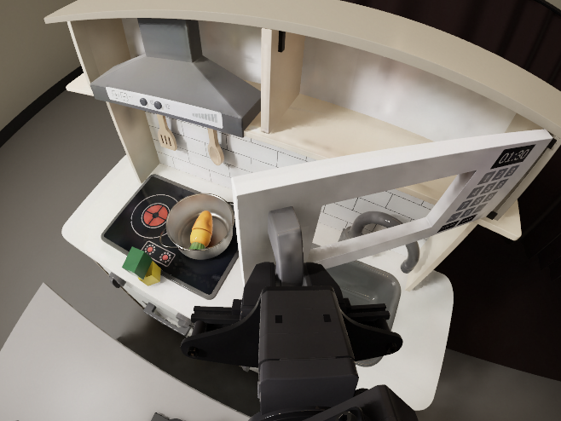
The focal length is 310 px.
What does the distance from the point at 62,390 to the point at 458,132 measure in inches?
32.86

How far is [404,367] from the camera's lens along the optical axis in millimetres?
430

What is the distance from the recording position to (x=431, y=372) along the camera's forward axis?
1.386 ft

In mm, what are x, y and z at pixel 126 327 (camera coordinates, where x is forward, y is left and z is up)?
(947, 552, -422)

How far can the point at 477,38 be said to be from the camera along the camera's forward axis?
768mm

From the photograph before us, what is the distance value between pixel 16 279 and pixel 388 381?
58.33 inches

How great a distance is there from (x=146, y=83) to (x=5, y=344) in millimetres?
702

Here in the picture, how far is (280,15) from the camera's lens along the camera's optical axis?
0.237 m

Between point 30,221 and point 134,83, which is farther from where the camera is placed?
point 30,221

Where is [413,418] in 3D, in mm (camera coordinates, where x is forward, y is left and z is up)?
(71, -41, -62)

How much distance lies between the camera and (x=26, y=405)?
403 millimetres

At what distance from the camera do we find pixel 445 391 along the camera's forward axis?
857 millimetres

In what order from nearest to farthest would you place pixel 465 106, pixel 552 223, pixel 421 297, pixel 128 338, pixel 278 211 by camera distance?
pixel 278 211 < pixel 465 106 < pixel 421 297 < pixel 128 338 < pixel 552 223

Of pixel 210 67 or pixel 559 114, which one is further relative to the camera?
pixel 210 67

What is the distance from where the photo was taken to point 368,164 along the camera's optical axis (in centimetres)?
14.7

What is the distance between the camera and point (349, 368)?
0.246ft

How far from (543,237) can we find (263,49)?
155.0 cm
